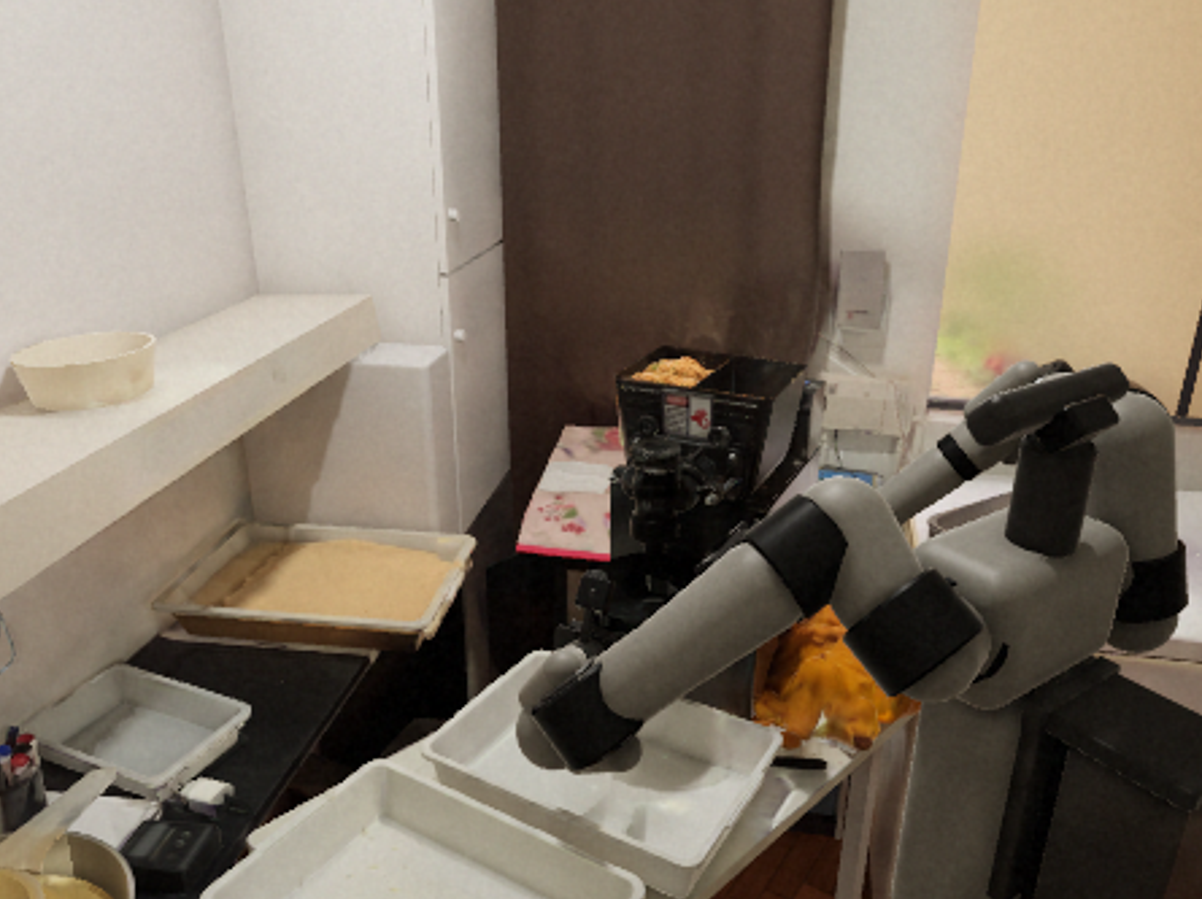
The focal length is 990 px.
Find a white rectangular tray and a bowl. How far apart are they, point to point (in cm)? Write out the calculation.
White rectangular tray: pixel (393, 641), depth ≈ 175.8 cm
Bowl: pixel (87, 357), depth ≈ 151.0 cm
Difference across the image ≈ 62.8 cm
Depth difference = 175.8 − 151.0 = 24.8 cm
Total distance = √(difference across the image² + depth difference²) = √(62.8² + 24.8²) = 67.5 cm
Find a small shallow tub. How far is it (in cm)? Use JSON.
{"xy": [114, 705], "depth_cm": 161.7}
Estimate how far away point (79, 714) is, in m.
1.562
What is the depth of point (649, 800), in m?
1.440
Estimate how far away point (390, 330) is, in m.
2.073
